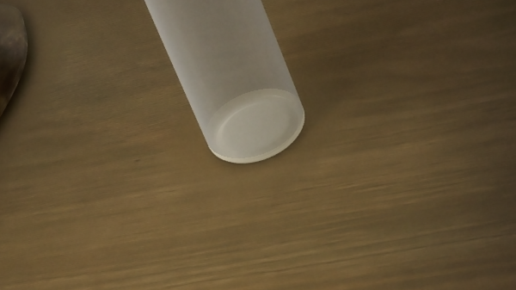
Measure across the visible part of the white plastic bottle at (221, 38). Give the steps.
Real size: about 5.0 cm
Endpoints: (171, 60), (268, 18)
Apparent size = sqrt((268 - 171)^2 + (60 - 18)^2) = 106 px
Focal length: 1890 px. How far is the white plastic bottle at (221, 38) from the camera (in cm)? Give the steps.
Distance = focal length * real size / apparent size = 1890 * 5.0 / 106 = 89.2 cm
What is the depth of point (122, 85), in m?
1.020
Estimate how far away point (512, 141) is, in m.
0.878
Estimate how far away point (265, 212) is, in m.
0.904
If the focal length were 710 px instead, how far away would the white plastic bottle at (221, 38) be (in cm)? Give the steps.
Distance = focal length * real size / apparent size = 710 * 5.0 / 106 = 33.5 cm
